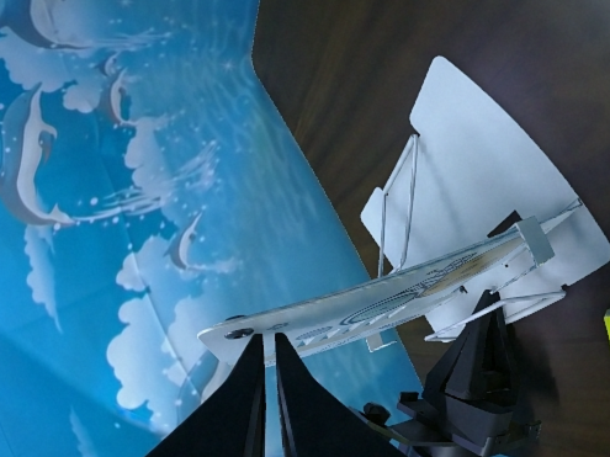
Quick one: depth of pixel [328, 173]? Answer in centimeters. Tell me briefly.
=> Roughly 38.0 cm.
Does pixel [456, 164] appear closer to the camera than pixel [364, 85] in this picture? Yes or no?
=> Yes.
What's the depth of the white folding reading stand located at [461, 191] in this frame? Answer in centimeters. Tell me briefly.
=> I'd estimate 21.1 cm.
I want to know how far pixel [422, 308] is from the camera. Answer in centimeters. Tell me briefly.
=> It's about 23.4 cm away.
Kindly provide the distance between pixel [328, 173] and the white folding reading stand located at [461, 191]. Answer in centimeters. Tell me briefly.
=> Around 19.3 cm, point to point.
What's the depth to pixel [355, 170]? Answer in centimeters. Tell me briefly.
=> I'd say 32.7 cm.
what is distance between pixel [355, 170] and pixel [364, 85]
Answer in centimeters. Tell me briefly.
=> Approximately 9.4 cm.
